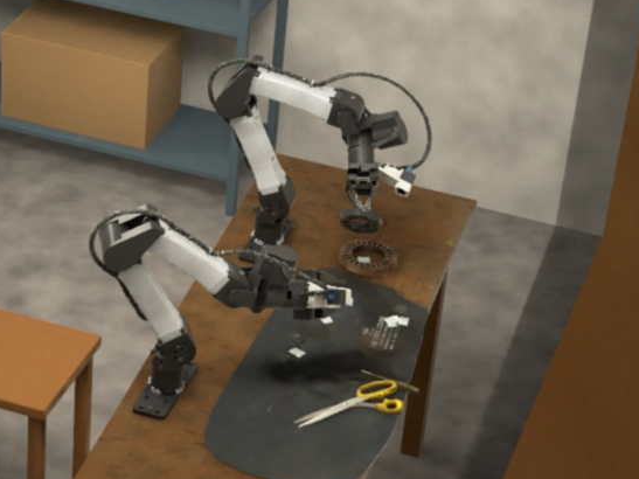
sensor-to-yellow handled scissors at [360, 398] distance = 4.12m
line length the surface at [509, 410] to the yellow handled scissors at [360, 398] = 1.34m
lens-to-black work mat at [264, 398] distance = 4.11m
